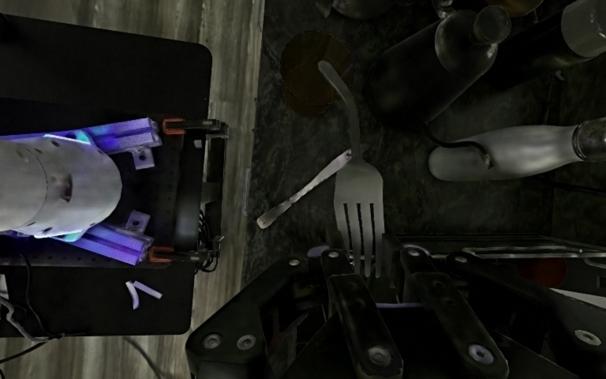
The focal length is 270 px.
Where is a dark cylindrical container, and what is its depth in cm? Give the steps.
Location: (529, 46)
Edges: (524, 29), (549, 74)
Size in pixels = √((549 - 524)² + (74 - 29)²) = 51 px
Real size ≈ 8.3 cm
Distance from the camera = focal length × real size / size in pixels = 270 × 8.3 / 51 = 43.9 cm
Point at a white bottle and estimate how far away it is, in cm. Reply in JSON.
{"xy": [514, 150], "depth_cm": 32.5}
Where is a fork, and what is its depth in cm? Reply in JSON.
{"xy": [353, 188], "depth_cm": 15.8}
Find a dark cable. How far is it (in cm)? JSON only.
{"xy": [28, 302], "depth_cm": 47.0}
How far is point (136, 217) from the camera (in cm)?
51.8
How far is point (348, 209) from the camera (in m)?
0.15
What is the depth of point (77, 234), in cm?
44.9
